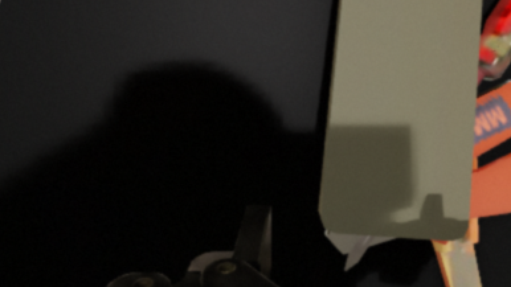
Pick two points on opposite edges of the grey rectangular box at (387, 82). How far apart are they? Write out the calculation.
Actual span ≈ 7.8 cm
Edge pixels: (330, 77), (476, 91)
Span in pixels = √((476 - 330)² + (91 - 77)²) = 147 px
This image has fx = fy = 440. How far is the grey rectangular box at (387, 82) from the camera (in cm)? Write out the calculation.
Distance from the camera = focal length · actual span / span in pixels = 440 · 7.8 / 147 = 23.3 cm
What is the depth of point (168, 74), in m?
0.27
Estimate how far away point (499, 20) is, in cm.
26.5
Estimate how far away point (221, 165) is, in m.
0.28
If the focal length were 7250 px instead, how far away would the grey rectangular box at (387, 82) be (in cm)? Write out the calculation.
Distance from the camera = focal length · actual span / span in pixels = 7250 · 7.8 / 147 = 384.7 cm
